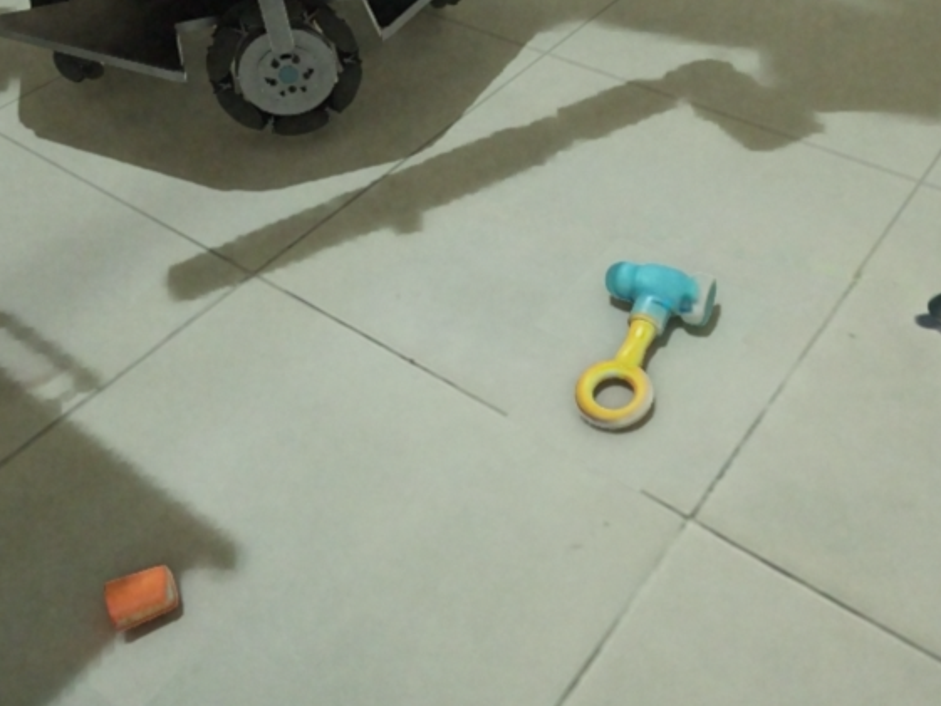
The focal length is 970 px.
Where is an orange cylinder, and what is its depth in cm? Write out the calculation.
Location: (150, 589)
Edges: (133, 573), (149, 619)
Apparent span = √((149 - 133)² + (619 - 573)²) = 49 px
Physical span ≈ 3.1 cm
Depth = focal length × physical span / apparent span = 970 × 3.1 / 49 = 61.4 cm
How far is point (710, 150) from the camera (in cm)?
99.2
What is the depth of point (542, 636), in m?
0.620
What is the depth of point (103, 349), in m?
0.813
